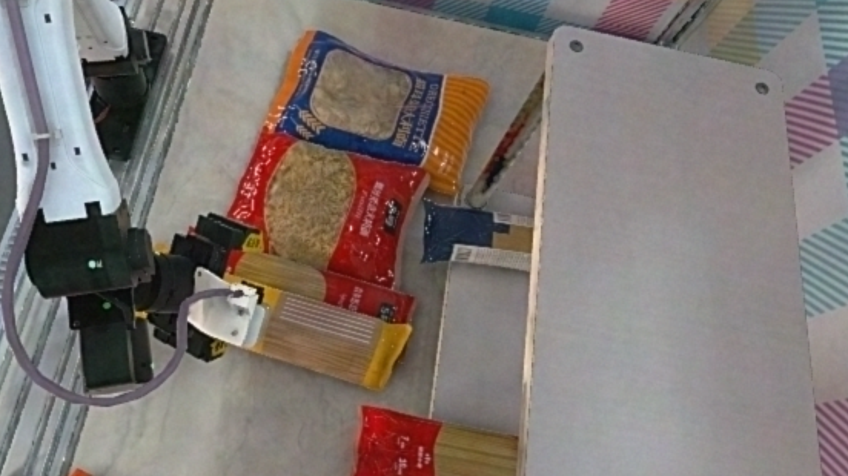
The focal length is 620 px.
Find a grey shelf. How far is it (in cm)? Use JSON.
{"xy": [678, 360], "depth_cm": 42.2}
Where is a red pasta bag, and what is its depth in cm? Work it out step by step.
Pixel: (314, 189)
Edge pixels: (239, 182), (407, 228)
Size in pixels = √((407 − 239)² + (228 − 182)²) = 174 px
True size ≈ 22.4 cm
Distance from the camera = focal length × true size ÷ size in pixels = 620 × 22.4 ÷ 174 = 79.8 cm
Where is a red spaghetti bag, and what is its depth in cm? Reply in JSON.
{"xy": [435, 466], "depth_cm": 62.5}
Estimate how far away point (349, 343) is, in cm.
70.4
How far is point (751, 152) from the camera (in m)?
0.492
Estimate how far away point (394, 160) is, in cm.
80.4
